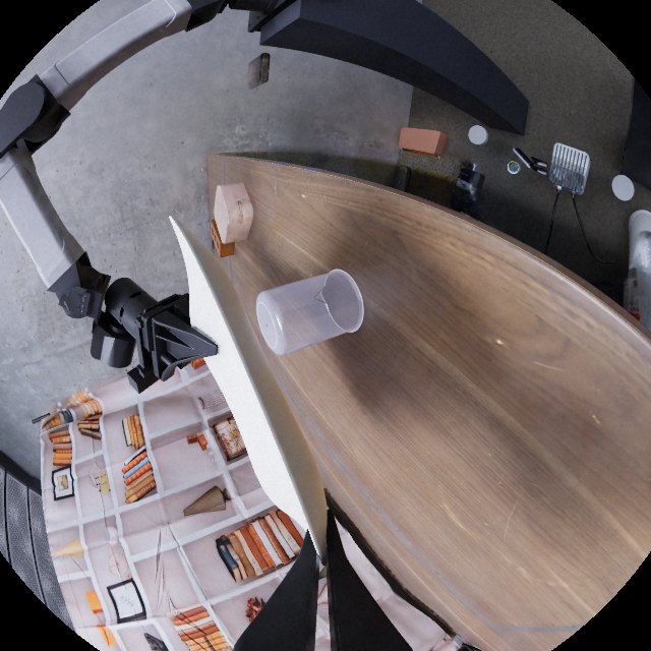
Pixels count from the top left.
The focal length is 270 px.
Q1. Tell me the distance between the camera and pixel (523, 447). Tell me briefly.
A1. Pixel (523, 447) has a depth from the camera of 159 mm.

Q2. Tell me the distance between the camera and the salmon pink block seen at (422, 137). Use a full sentence.
A2. The salmon pink block seen at (422, 137) has a depth from the camera of 892 mm.

Q3. Tell me the distance between the camera and the clear measuring cup seen at (285, 314). Use a full sentence.
A3. The clear measuring cup seen at (285, 314) has a depth from the camera of 246 mm.

